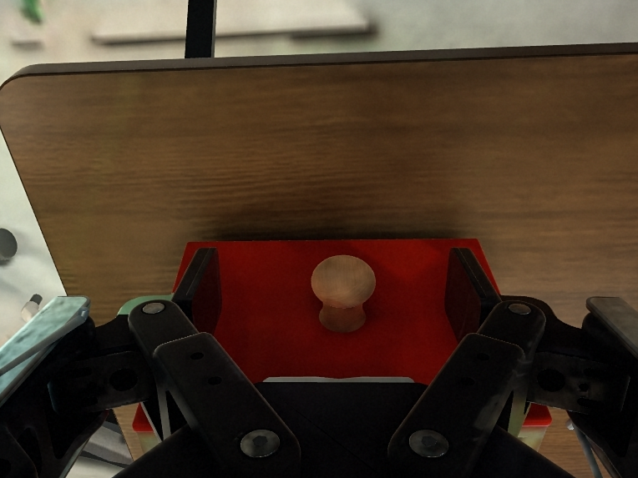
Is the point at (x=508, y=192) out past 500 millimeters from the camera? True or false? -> false
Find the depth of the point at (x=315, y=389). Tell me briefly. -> From the viewpoint of this photo, the point at (x=315, y=389) is 106 millimeters away.
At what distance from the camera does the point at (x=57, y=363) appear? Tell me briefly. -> The point at (x=57, y=363) sits 114 millimeters from the camera.
